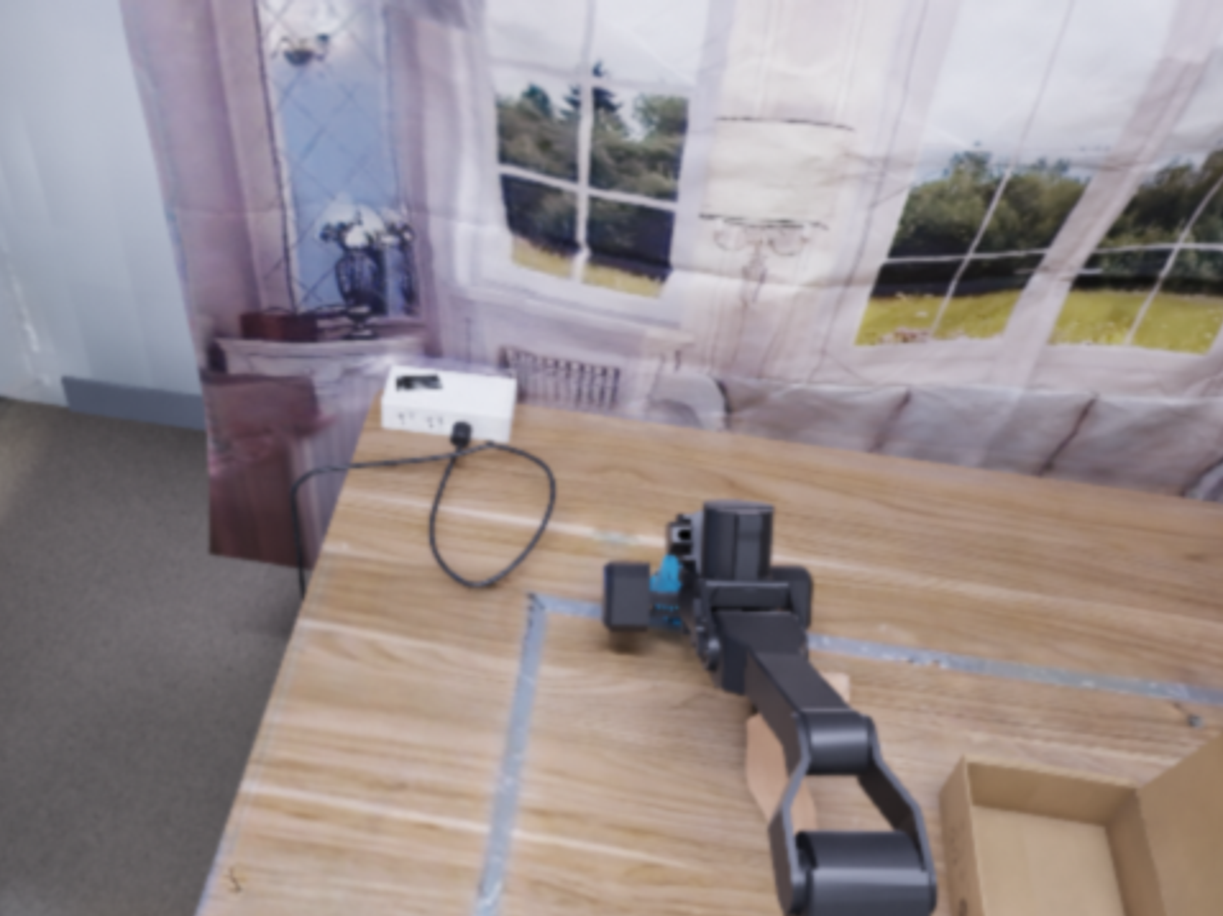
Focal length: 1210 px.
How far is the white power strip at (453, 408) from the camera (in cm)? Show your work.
Real size ≈ 14.3 cm
Endpoints: (381, 400), (513, 416)
Size in pixels = sqrt((513 - 381)^2 + (416 - 400)^2) = 133 px
Depth = focal length * real size / size in pixels = 1210 * 14.3 / 133 = 130.1 cm
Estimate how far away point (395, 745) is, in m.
1.06
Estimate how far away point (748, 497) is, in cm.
128.2
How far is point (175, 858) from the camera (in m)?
1.87
